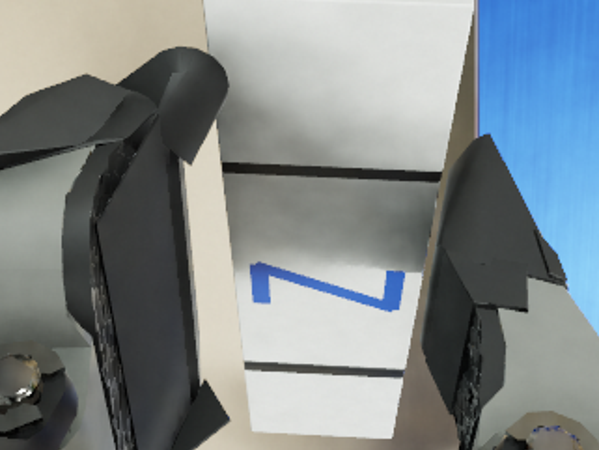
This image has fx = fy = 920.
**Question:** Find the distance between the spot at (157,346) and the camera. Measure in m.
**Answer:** 0.113 metres

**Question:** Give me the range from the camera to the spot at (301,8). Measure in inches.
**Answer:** 3.7 inches

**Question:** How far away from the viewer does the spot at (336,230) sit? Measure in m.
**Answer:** 0.128 metres

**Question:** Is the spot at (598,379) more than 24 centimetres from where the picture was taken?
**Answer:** no

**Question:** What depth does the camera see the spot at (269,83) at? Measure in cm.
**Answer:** 10.3 centimetres

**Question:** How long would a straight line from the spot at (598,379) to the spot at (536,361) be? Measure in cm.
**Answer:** 0.7 centimetres

